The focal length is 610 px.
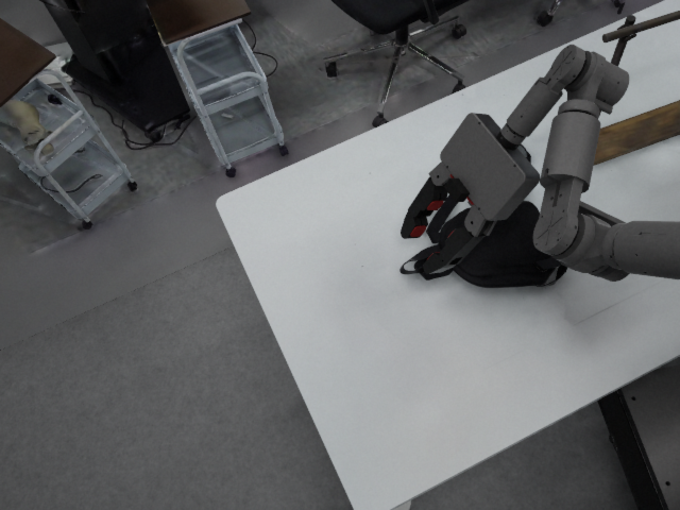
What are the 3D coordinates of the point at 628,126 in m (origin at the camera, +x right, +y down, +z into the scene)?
(0.675, -0.299, 1.422)

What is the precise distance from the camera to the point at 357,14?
6.754 ft

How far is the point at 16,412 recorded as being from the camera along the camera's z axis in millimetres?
2049

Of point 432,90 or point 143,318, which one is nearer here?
point 143,318

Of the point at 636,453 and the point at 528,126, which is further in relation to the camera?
the point at 636,453

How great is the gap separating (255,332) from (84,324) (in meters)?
0.631

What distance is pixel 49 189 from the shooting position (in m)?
2.407

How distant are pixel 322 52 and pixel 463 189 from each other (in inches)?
71.85

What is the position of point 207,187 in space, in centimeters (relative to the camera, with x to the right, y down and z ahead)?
(-52.8, -26.9, 242.6)

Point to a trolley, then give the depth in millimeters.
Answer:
(204, 27), 1840 millimeters

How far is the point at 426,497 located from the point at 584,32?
204.1 centimetres

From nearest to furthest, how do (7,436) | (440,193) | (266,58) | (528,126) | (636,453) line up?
(528,126) < (440,193) < (636,453) < (7,436) < (266,58)

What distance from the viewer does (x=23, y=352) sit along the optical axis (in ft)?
7.072

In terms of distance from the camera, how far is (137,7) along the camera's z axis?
2.544m

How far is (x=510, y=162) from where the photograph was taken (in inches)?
40.83

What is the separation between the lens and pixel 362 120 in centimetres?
251.4

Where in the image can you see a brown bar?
(635, 29)

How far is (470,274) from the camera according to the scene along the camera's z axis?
1.254 metres

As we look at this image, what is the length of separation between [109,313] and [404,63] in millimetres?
1593

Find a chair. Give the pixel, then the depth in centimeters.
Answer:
(393, 14), 200.9 centimeters
